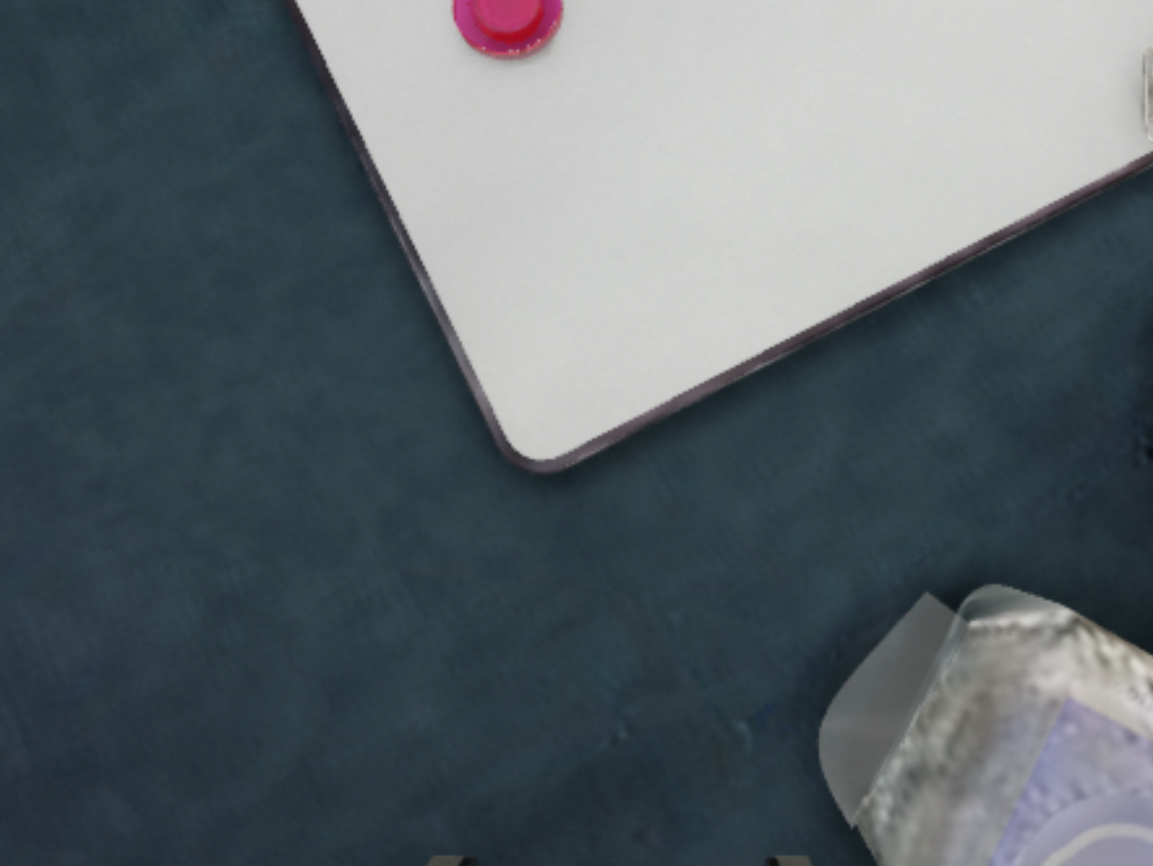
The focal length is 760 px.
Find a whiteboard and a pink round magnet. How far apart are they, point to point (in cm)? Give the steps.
Whiteboard: pixel (854, 32), depth ≈ 21.2 cm
Pink round magnet: pixel (502, 16), depth ≈ 20.4 cm
Offset in the image plane ≈ 9.7 cm
Depth offset = 21.2 - 20.4 = 0.8 cm
Distance = sqrt(offset in the image plane^2 + depth offset^2) = sqrt(9.7^2 + 0.8^2) = 9.7 cm
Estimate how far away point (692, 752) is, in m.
0.19
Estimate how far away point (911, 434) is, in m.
0.20
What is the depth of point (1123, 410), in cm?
20.2
